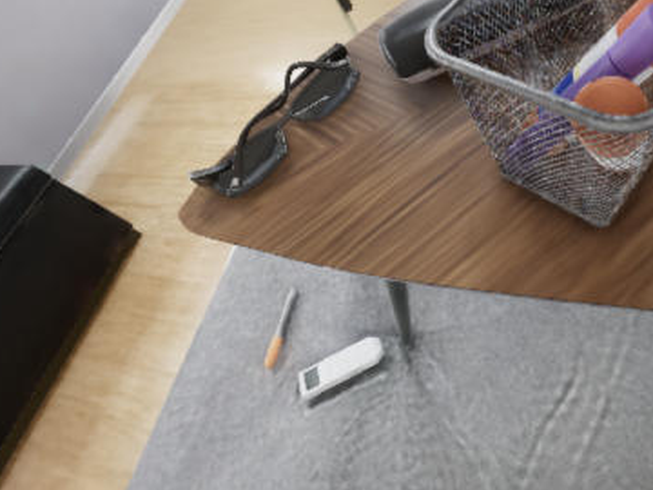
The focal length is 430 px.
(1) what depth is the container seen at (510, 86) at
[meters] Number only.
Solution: 0.13
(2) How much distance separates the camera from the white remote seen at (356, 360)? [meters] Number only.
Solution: 0.72
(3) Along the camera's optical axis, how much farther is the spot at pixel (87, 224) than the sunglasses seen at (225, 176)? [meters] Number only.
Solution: 1.32
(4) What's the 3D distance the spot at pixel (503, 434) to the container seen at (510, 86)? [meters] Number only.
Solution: 0.57
